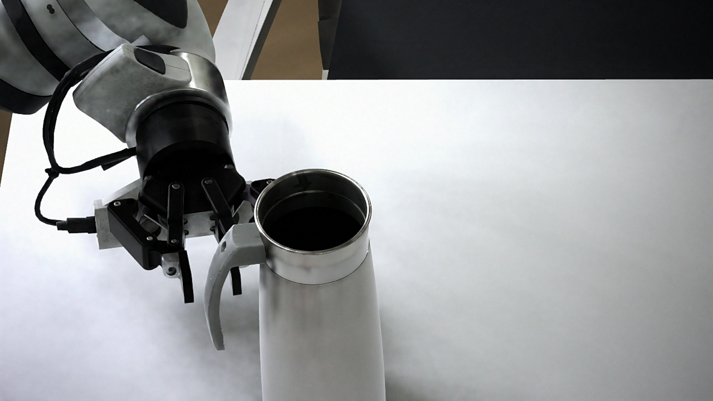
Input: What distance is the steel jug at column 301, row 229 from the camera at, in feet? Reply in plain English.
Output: The estimated depth of the steel jug at column 301, row 229 from the camera is 6.3 feet.
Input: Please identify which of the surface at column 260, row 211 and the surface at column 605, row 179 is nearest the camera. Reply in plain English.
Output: Comparing how far the surface at column 260, row 211 and the surface at column 605, row 179 are from the camera, the nearer is the surface at column 260, row 211.
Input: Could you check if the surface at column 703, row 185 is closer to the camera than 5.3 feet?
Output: no
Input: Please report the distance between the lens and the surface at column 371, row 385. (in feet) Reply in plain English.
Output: The surface at column 371, row 385 is at a depth of 6.4 feet.
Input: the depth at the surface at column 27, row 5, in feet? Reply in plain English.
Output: The surface at column 27, row 5 lies at roughly 6.7 feet from the camera.
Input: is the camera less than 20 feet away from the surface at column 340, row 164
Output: yes
